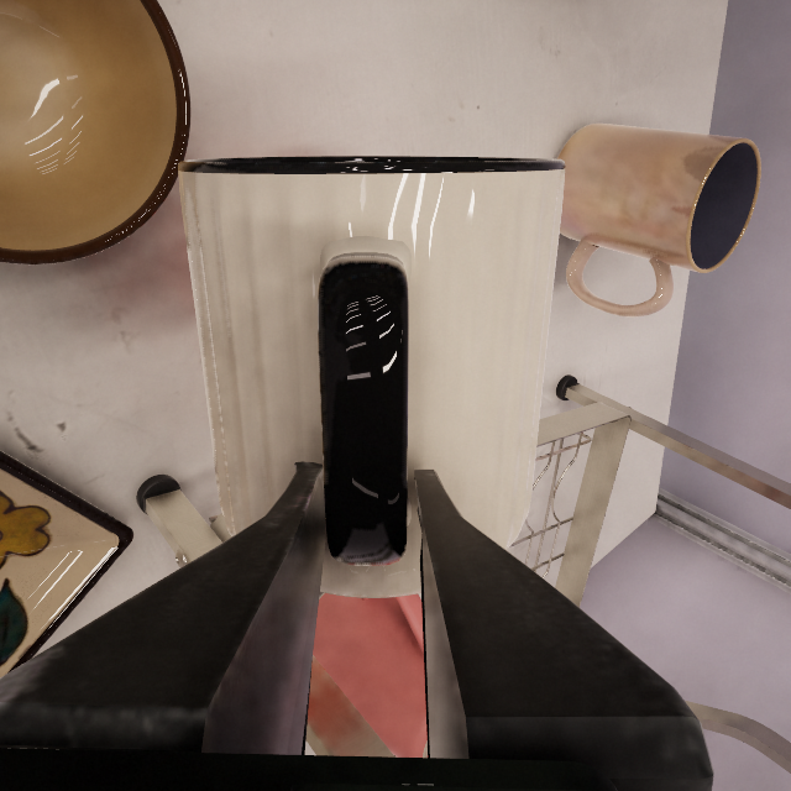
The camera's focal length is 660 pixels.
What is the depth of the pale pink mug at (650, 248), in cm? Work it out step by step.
Real size ≈ 12.4 cm
Edges: (643, 316), (663, 130)
Apparent size = sqrt((663 - 643)^2 + (316 - 130)^2) = 187 px
Distance = focal length * real size / apparent size = 660 * 12.4 / 187 = 43.8 cm
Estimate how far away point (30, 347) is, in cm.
30.8
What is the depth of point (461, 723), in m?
0.066
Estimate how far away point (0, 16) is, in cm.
24.7
